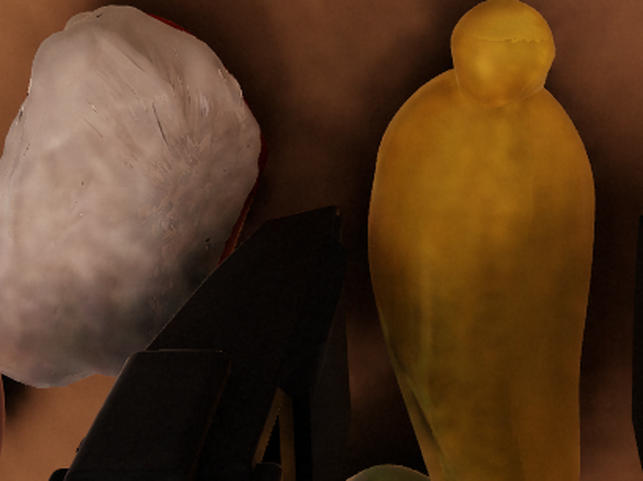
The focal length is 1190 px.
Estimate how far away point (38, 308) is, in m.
0.121
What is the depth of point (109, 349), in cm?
12.5
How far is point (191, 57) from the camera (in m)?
0.119
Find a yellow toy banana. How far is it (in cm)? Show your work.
Location: (518, 234)
Endpoints: (367, 239), (593, 239)
Span in the image = 593 − 367 = 226 px
Physical span ≈ 2.5 cm
Depth = focal length × physical span ÷ span in the image = 1190 × 2.5 ÷ 226 = 13.2 cm
